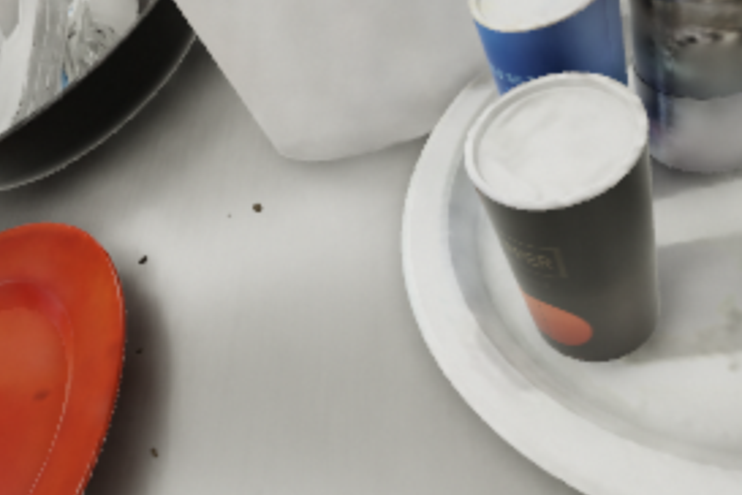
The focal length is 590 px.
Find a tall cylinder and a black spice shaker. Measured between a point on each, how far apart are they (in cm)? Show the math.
Tall cylinder: pixel (710, 9), depth ≈ 16.0 cm
Black spice shaker: pixel (563, 246), depth ≈ 13.9 cm
Offset in the image plane ≈ 8.0 cm
Depth offset = 16.0 − 13.9 = 2.1 cm
Straight-line distance = √(offset in the image plane² + depth offset²) = √(8.0² + 2.1²) = 8.3 cm
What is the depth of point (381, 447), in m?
0.212
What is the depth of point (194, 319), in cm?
28.7
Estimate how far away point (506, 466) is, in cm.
19.0
